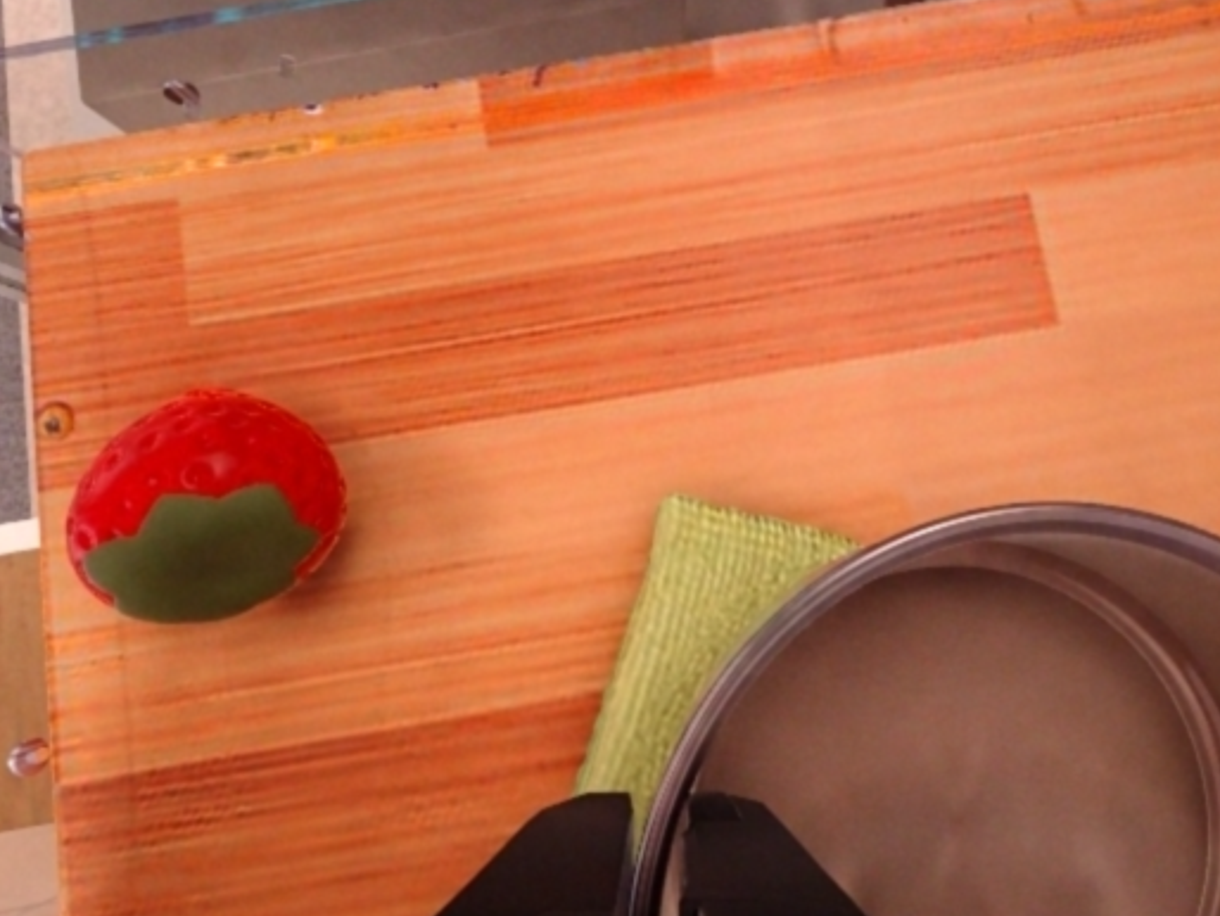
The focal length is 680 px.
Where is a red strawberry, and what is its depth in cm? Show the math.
Pixel: (202, 504)
Edge pixels: (149, 412), (255, 607)
Span in pixels = √((255 − 149)² + (607 − 412)²) = 222 px
Physical span ≈ 3.7 cm
Depth = focal length × physical span / span in pixels = 680 × 3.7 / 222 = 11.3 cm
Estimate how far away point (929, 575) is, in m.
0.104
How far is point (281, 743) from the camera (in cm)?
13.6
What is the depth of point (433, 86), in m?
0.152
